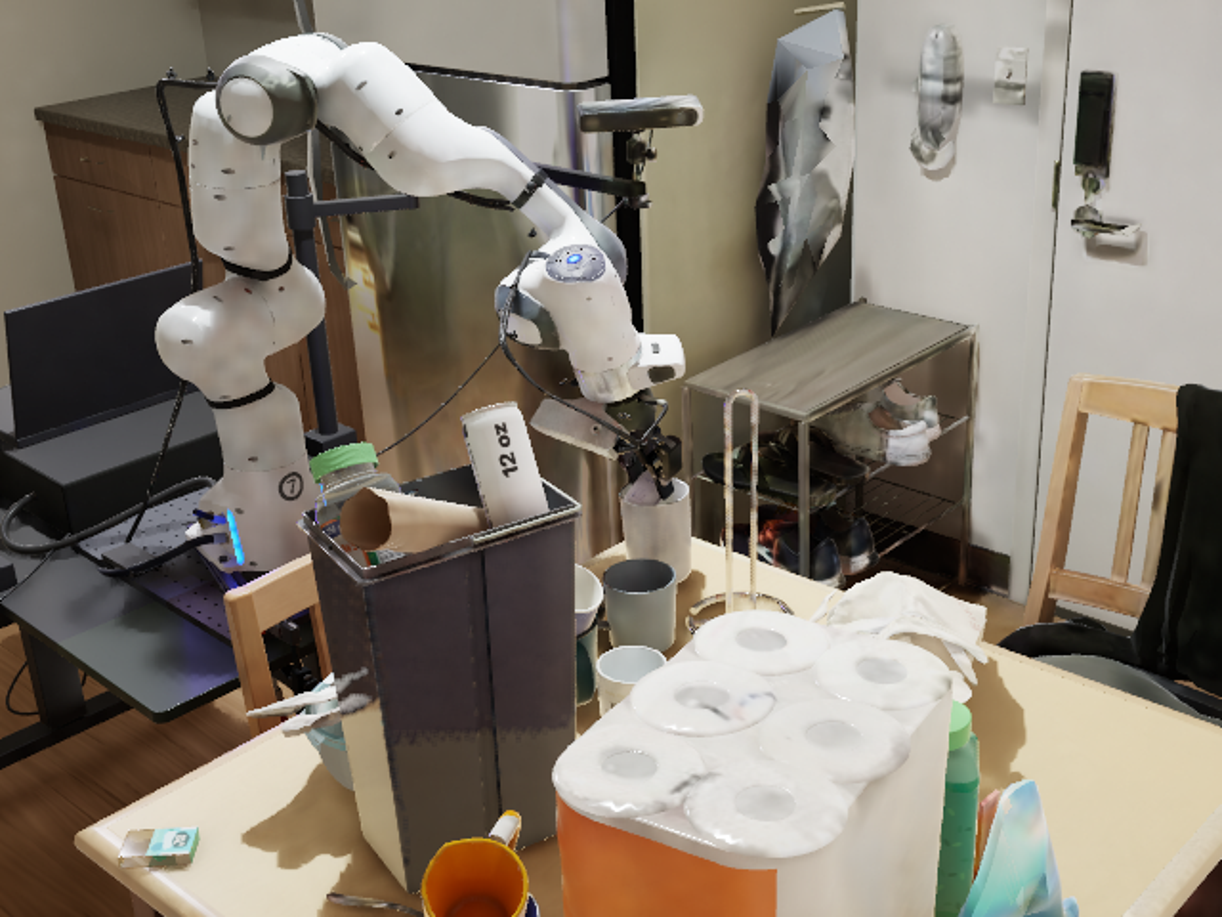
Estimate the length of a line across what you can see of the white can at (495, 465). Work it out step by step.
Actual size ≈ 5.8 cm
Edges: (473, 472), (534, 455)
Size in pixels = √((534 - 473)² + (472 - 455)²) = 63 px
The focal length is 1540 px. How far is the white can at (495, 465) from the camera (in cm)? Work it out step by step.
Depth = focal length × actual size / size in pixels = 1540 × 5.8 / 63 = 141.8 cm
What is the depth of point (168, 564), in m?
2.16
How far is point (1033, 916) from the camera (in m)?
1.22
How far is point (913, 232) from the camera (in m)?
3.33
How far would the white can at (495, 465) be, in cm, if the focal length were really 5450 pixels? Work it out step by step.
Depth = focal length × actual size / size in pixels = 5450 × 5.8 / 63 = 501.7 cm
